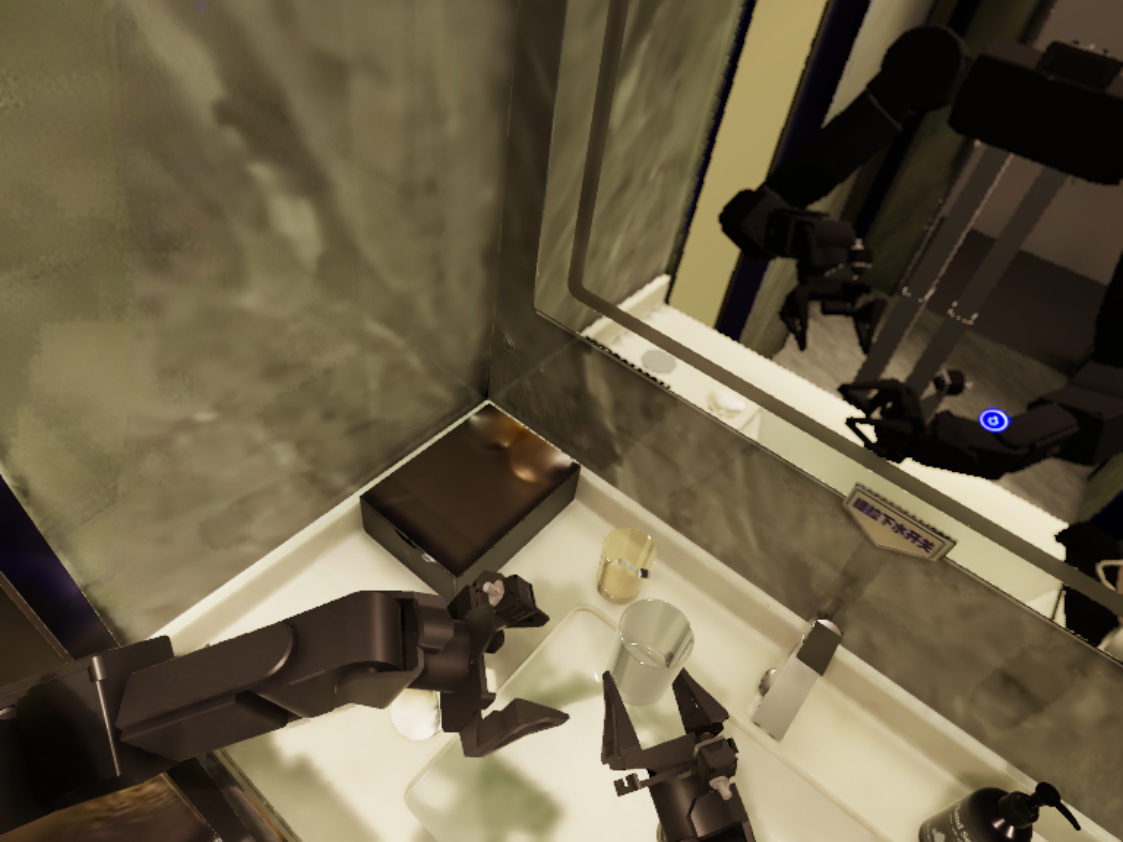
the clear tumbler measured width: 6 centimeters.
camera range to the clear tumbler: 68 centimeters.
the dark brown box camera range: 98 centimeters.
real length of the clear tumbler: 10 centimeters.
the tap lever depth: 74 centimeters.
the tap at (777,711) depth value: 74 centimeters.
